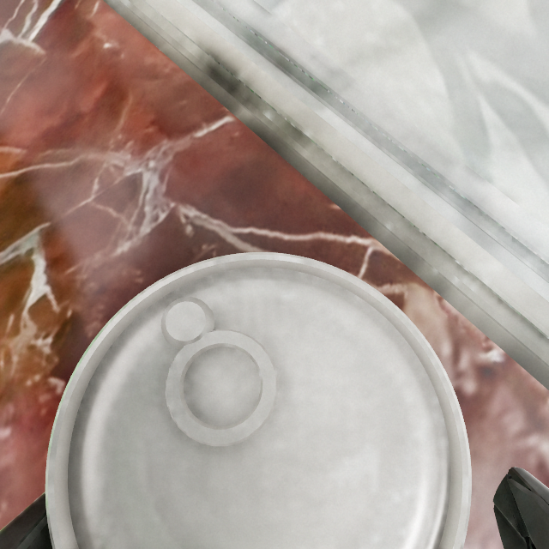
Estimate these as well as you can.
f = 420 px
Prompt: Measure the surface at (99, 250) to the surface at (318, 197), straight line. Answer in cm. Answer in a sentence.
Response: Measured in 3D, the distance from the surface at (99, 250) to the surface at (318, 197) is 8 centimetres.

Prompt: Can you tell if the surface at (318, 197) is more than 9 centimetres away from the camera? Write 1 for yes and 0 for no.
Response: 1

Prompt: Hey, which is nearer the camera, the surface at (99, 250) or the surface at (217, 326)? Answer in a sentence.
Response: Weighing the surface at (99, 250) against the surface at (217, 326) for camera distance, the nearer is the surface at (217, 326).

